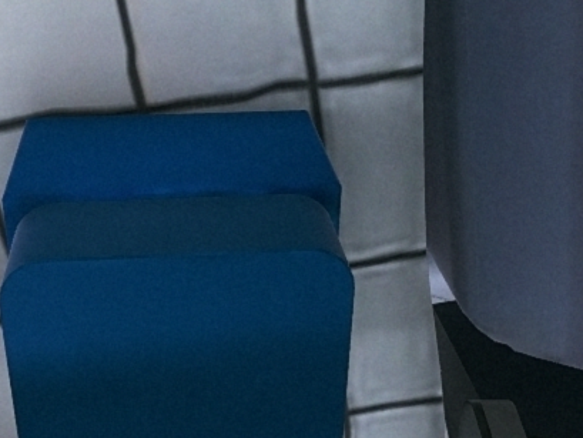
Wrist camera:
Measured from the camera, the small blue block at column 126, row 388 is 152mm away.
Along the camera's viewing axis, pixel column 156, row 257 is 141mm out.
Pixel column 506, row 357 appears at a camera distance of 582mm.
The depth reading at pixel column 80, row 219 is 150mm.
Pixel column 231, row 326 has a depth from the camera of 149mm.
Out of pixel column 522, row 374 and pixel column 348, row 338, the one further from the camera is pixel column 522, row 374.
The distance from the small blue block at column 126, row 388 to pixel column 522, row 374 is 454mm.
